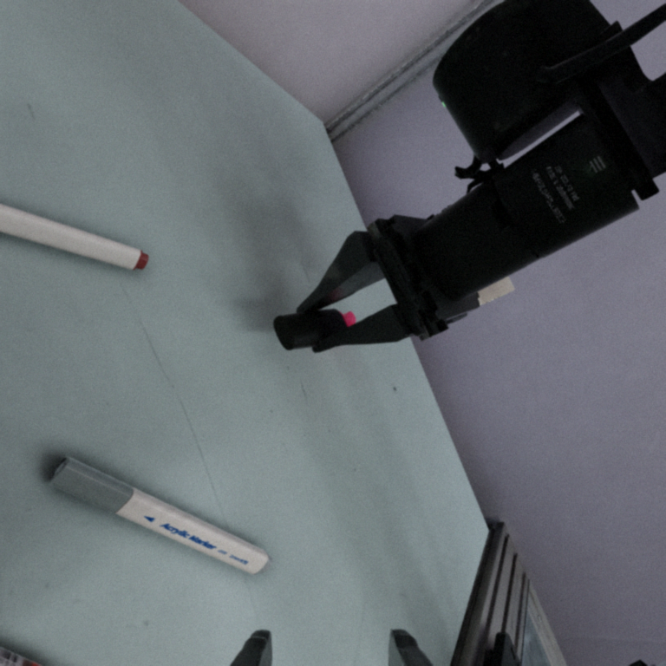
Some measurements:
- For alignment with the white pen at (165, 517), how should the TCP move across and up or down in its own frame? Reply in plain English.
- Aligning the claw with the white pen at (165, 517) in gripper coordinates takes 7.7 centimetres to the left and 3.5 centimetres down.
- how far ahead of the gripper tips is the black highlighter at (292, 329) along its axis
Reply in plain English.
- Moving straight along its axis, the tool tip reaches the level of the black highlighter at (292, 329) after 16.5 centimetres.
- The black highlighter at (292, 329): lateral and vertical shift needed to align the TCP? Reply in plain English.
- In the wrist camera view, aligning the jaws with the black highlighter at (292, 329) takes a move of 2.6 centimetres to the left and 2.0 centimetres up.
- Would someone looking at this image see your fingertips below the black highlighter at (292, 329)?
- Yes.
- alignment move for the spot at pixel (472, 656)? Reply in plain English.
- To center the spot at pixel (472, 656) on the tool axis, the gripper moves 13.5 centimetres to the right and 31.2 centimetres down.
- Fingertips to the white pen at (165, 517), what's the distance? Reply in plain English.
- The Euclidean distance from the gripper fingertips to the white pen at (165, 517) is 10.6 centimetres.
